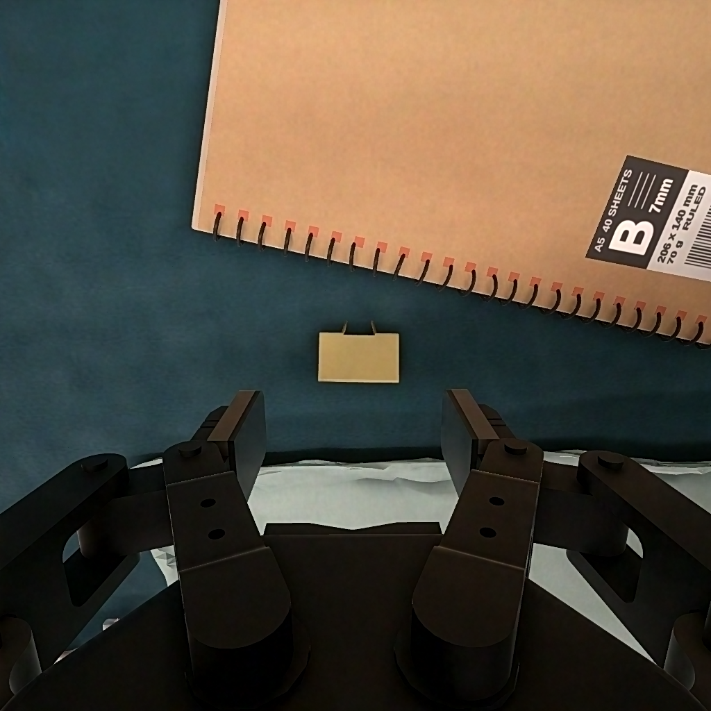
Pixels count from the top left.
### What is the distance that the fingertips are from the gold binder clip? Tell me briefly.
The fingertips are 0.047 m from the gold binder clip.

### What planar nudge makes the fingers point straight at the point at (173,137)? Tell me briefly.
0.064 m left and 0.088 m up.

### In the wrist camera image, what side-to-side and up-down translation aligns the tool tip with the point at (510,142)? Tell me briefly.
Just 0.054 m right and 0.085 m up.

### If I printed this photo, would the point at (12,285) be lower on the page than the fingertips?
No.

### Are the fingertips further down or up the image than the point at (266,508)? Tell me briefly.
In the image, the fingertips appear further up.

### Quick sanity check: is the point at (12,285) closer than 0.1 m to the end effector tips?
No

